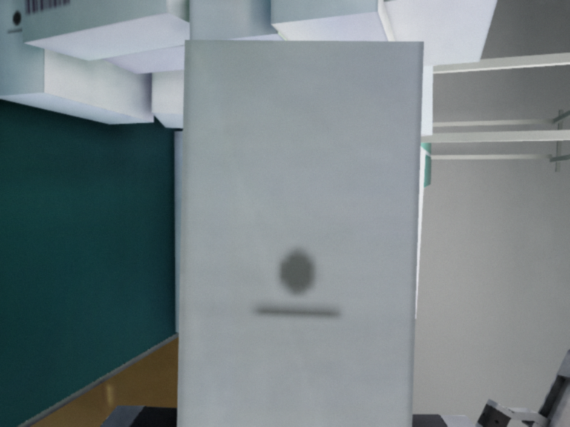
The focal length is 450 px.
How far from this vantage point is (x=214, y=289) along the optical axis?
0.065 meters

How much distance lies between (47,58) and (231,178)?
0.594ft

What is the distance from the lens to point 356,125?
6.4cm

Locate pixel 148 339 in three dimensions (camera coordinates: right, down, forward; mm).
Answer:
(-101, 93, 334)

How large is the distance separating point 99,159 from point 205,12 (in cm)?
15.4

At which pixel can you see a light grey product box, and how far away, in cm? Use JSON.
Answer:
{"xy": [328, 141], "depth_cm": 6.4}

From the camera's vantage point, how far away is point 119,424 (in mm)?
75

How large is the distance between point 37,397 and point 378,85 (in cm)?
26.1

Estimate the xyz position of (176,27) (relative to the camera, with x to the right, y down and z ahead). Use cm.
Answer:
(-4.1, -7.1, 17.2)

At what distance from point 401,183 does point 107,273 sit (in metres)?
0.266

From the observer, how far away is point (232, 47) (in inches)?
2.53

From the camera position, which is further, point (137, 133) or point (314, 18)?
point (137, 133)

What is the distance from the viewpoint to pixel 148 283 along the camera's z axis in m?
0.331

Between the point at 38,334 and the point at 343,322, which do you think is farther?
the point at 38,334

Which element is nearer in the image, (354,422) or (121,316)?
(354,422)

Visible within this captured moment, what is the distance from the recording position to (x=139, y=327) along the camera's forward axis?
0.323m

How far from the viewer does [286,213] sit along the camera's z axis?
0.064 meters

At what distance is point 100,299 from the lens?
0.938 feet
